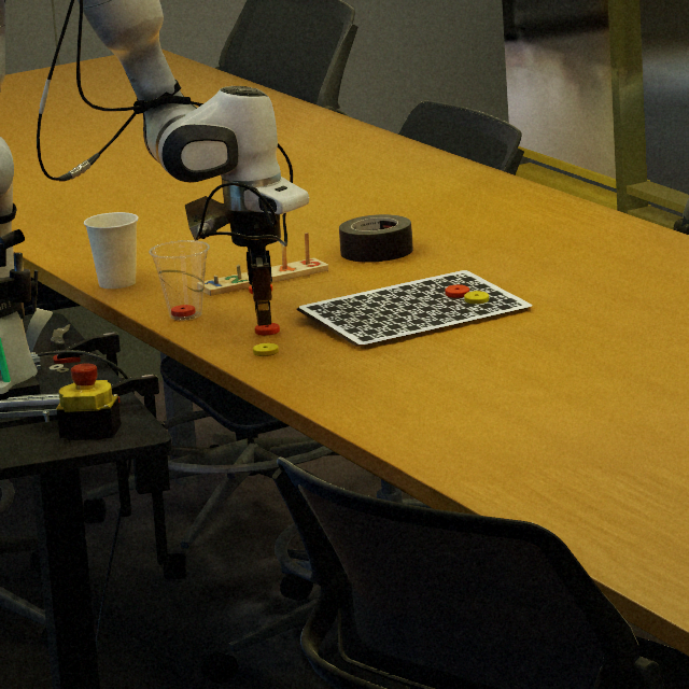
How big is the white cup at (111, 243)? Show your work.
Actual size ≈ 12.9 cm
Opposite edges: (111, 213), (111, 288)
Apparent size = 288 - 213 = 75 px
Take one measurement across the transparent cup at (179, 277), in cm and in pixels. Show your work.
Actual size ≈ 13.0 cm
Opposite edges: (179, 240), (179, 320)
Apparent size = 320 - 240 = 80 px
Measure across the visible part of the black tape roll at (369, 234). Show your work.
Actual size ≈ 12.0 cm
Opposite edges: (339, 241), (412, 235)
Apparent size = √((412 - 339)² + (241 - 235)²) = 73 px
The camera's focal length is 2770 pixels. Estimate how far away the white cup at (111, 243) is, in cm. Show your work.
Depth = focal length × actual size / apparent size = 2770 × 12.9 / 75 = 476.4 cm
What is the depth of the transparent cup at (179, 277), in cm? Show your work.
Depth = focal length × actual size / apparent size = 2770 × 13.0 / 80 = 450.1 cm
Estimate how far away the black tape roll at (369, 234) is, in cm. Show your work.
Depth = focal length × actual size / apparent size = 2770 × 12.0 / 73 = 455.3 cm
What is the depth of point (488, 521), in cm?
288.6
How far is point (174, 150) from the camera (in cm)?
402.8
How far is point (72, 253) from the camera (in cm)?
470.5
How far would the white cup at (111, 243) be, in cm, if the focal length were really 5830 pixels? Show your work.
Depth = focal length × actual size / apparent size = 5830 × 12.9 / 75 = 1002.8 cm
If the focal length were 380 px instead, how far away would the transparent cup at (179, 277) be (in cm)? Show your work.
Depth = focal length × actual size / apparent size = 380 × 13.0 / 80 = 61.8 cm
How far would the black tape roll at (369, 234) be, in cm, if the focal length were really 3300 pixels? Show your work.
Depth = focal length × actual size / apparent size = 3300 × 12.0 / 73 = 542.5 cm
